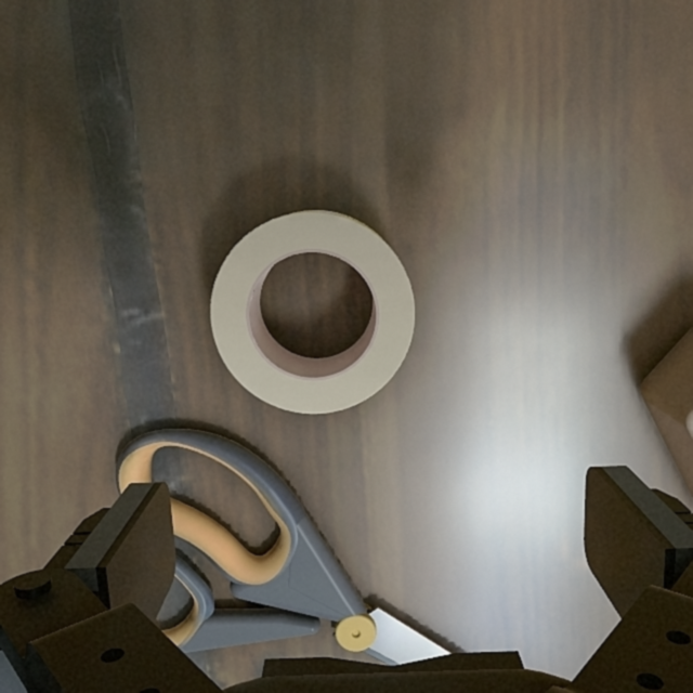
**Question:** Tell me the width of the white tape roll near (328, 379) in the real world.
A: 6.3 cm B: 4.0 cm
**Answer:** A

